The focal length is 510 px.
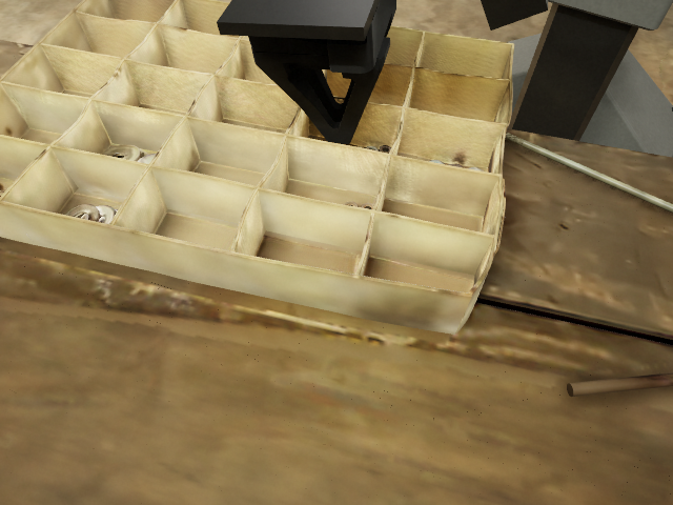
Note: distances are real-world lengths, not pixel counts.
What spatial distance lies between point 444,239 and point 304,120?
12.8 cm

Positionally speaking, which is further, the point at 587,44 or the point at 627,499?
the point at 587,44

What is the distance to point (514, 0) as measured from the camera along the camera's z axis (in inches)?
8.38

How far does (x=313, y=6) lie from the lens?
0.720 feet

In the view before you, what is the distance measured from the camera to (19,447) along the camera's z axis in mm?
234

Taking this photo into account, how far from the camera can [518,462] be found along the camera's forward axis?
233 mm

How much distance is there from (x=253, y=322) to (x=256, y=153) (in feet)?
0.360

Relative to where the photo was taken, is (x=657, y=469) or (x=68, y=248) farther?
(x=68, y=248)

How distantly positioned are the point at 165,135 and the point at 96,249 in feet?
0.290

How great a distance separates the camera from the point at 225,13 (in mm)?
224

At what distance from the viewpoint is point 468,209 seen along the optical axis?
312 millimetres

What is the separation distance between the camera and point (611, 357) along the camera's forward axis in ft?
0.865

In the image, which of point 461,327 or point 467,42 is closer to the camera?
point 461,327

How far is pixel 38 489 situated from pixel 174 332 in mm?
89

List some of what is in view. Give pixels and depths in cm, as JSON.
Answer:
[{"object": "long thin rod", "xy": [579, 166], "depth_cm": 33.6}]

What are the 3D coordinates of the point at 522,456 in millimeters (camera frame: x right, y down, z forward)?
(86, 94, 235)

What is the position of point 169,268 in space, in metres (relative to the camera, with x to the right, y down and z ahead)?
(-0.092, 0.009, 0.281)

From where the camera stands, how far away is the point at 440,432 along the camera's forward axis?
240mm
